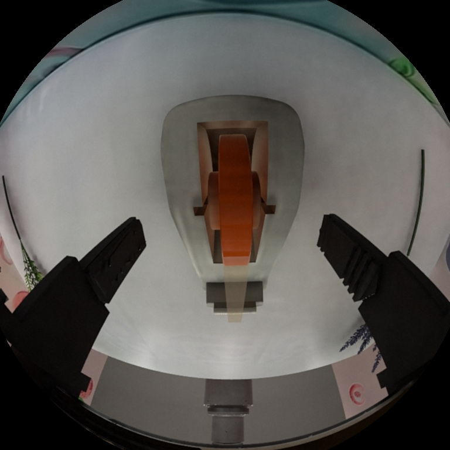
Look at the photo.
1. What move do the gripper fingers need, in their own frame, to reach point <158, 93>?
Estimate: 47 millimeters to the left, 74 millimeters up and 46 millimeters forward.
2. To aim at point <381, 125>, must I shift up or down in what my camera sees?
The gripper should go up.
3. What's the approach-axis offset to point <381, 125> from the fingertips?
I'd say 47 millimeters.
